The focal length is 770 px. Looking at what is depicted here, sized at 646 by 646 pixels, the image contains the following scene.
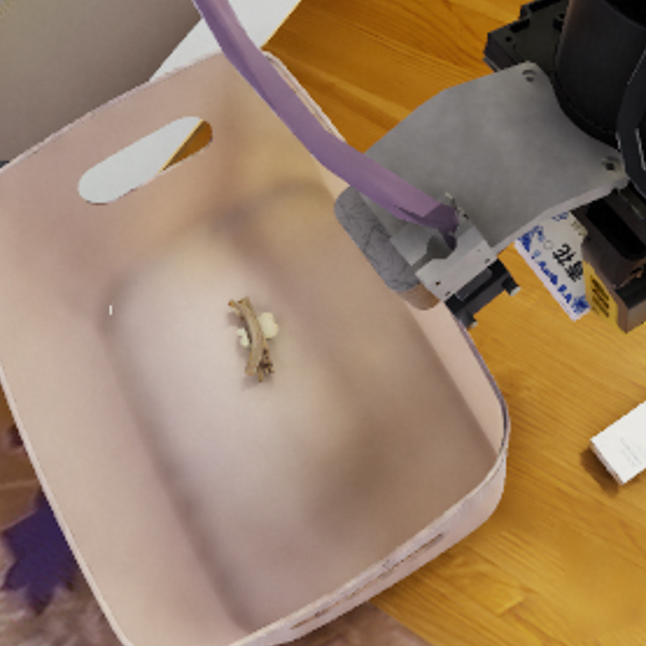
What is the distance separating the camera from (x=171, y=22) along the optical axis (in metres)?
0.977

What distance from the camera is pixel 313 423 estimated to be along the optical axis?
46.0 cm

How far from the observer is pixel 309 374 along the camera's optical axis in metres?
0.474

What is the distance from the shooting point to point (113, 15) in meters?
0.915

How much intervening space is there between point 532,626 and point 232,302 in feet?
0.850

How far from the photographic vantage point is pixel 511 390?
1.424 ft

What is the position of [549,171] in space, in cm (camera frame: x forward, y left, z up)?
(22.0, -6.6, 4.4)

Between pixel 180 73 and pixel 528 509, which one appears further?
pixel 180 73

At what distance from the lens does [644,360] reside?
41.7 centimetres

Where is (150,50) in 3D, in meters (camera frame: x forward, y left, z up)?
(0.972, 0.186, 0.309)

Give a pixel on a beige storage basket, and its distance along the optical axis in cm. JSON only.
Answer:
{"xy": [299, 488], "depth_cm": 44.7}

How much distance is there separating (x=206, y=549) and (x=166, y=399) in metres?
0.097

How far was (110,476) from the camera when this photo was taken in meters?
0.419

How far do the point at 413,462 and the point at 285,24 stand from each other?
344 millimetres

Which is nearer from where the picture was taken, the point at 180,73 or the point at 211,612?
the point at 211,612

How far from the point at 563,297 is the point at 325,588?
21.4 cm

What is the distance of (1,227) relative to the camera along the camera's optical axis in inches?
18.12
